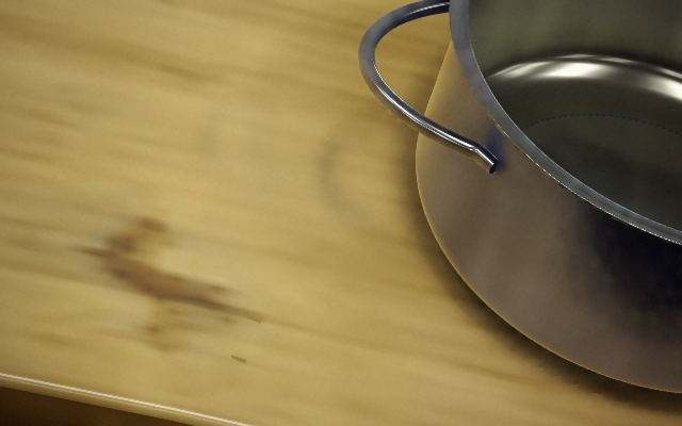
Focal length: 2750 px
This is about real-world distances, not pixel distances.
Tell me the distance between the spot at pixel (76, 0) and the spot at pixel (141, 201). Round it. about 0.07 metres
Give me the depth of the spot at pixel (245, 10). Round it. about 0.68 metres
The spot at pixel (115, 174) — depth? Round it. about 0.63 metres
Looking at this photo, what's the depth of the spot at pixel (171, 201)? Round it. about 0.62 metres
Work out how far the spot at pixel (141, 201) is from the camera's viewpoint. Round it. about 0.62 metres
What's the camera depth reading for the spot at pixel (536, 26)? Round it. about 0.67 metres
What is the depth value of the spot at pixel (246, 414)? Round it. about 0.58 metres
